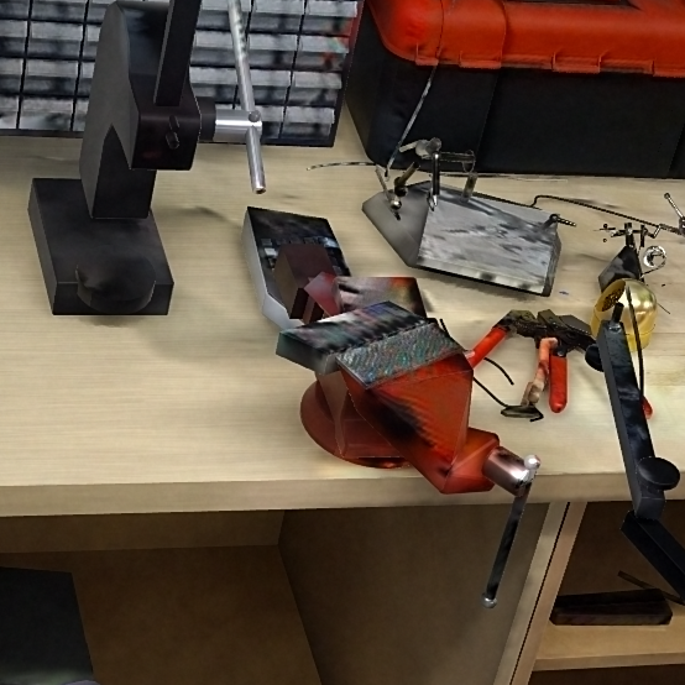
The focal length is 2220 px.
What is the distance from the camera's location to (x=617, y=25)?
253.0 cm

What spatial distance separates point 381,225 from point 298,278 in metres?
0.290

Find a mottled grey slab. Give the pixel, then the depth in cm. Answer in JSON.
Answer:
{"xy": [487, 252], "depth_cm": 240.8}

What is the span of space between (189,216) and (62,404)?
1.222 feet

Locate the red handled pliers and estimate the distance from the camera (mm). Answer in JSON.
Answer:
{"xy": [566, 344], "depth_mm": 2350}

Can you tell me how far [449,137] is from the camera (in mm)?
2565

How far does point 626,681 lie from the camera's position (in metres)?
2.857

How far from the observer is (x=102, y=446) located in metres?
2.089

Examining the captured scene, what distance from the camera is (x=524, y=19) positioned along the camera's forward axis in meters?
2.498

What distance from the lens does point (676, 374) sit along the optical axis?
235.7 cm

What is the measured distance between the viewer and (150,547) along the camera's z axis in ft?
10.384

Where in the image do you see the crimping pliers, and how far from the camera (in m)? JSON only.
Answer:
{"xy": [516, 322], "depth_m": 2.356}

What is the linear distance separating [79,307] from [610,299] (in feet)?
1.863

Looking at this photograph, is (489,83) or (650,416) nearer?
(650,416)

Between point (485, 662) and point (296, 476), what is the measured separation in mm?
436

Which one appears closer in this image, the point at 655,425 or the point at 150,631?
the point at 655,425

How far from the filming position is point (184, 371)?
2204mm

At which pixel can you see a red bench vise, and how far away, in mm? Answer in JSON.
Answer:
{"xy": [369, 401], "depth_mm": 2001}

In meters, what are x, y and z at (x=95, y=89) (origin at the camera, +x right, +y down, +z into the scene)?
(-0.252, -0.258, 2.265)

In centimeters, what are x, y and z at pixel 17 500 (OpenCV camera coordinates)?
(-29.8, 14.5, 203.5)

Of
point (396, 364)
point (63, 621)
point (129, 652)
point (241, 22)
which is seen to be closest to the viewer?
point (396, 364)
